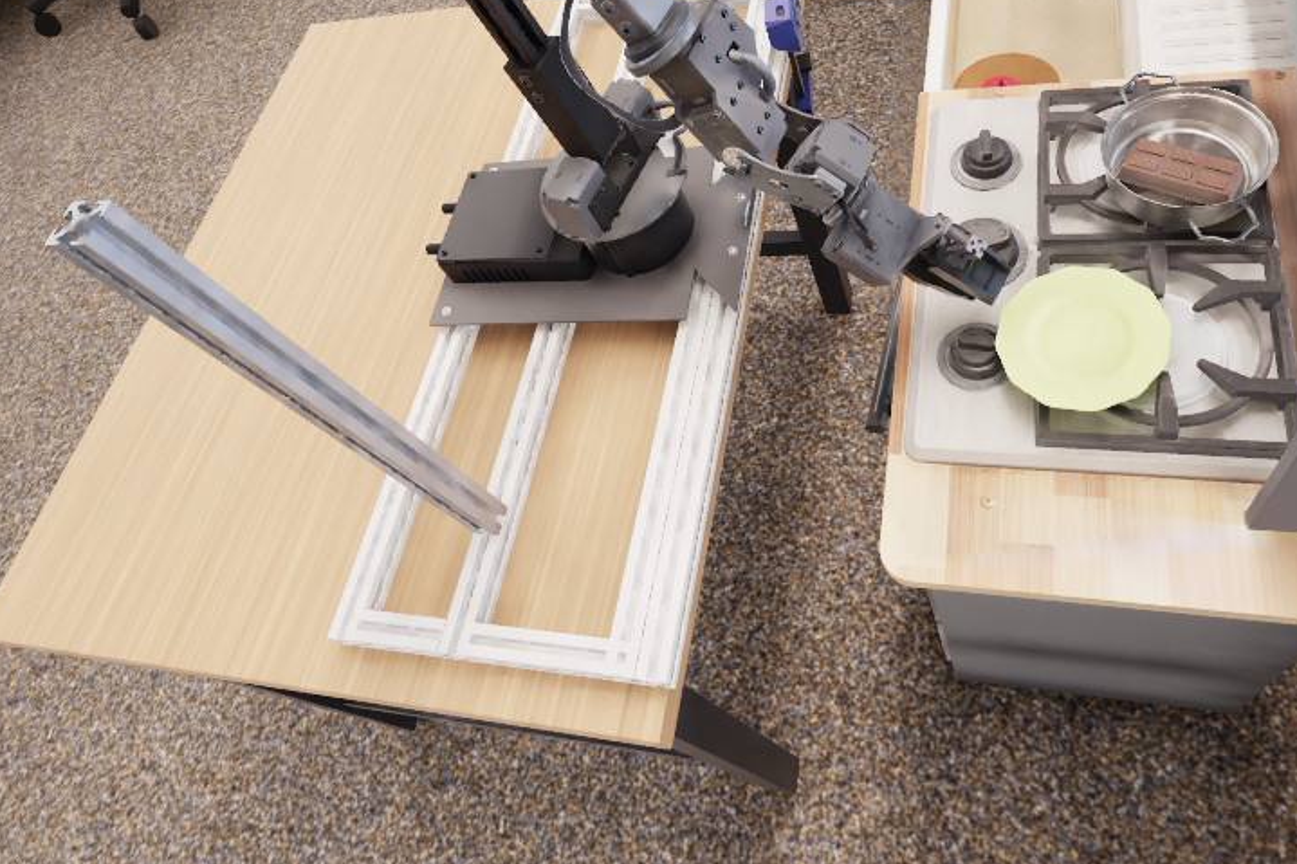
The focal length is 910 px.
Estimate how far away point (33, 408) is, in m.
1.587
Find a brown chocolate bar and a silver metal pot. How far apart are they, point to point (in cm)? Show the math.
Brown chocolate bar: at (1204, 168), depth ≈ 56.5 cm
Silver metal pot: at (1220, 128), depth ≈ 58.8 cm
Gap in the image plane ≈ 3.7 cm
Depth gap = 58.8 - 56.5 = 2.3 cm
Distance = √(gap in the image plane² + depth gap²) = √(3.7² + 2.3²) = 4.4 cm
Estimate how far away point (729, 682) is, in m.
1.041
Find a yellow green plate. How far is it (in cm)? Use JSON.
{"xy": [1076, 329], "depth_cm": 54.3}
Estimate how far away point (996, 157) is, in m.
0.634
